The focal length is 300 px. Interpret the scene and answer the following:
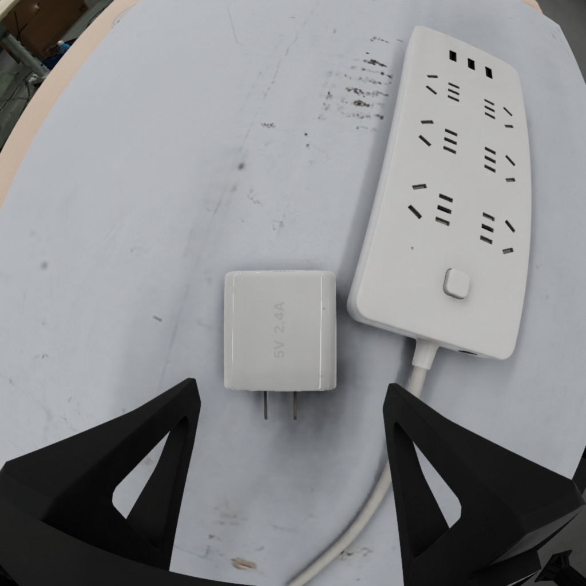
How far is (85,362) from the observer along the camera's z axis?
15.0cm

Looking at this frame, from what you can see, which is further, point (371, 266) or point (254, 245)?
point (254, 245)

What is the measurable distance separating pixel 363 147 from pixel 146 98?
158 millimetres

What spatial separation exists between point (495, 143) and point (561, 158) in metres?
0.104

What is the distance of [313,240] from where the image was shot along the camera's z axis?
0.153 m

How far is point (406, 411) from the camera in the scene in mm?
84

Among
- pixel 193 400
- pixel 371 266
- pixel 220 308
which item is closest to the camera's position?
pixel 193 400

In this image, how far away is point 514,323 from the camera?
119 mm

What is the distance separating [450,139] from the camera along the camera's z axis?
131 millimetres

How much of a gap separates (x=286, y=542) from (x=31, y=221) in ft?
0.916

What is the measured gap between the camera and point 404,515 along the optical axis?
2.90 inches

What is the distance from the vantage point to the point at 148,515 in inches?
2.77

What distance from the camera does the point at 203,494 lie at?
0.139m

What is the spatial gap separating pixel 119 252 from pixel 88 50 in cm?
27.8

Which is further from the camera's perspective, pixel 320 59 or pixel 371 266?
pixel 320 59

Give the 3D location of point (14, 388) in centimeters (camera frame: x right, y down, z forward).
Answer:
(-20.7, 7.1, 14.9)

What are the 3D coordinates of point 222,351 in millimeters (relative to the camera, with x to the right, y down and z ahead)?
(-36, 29, 148)
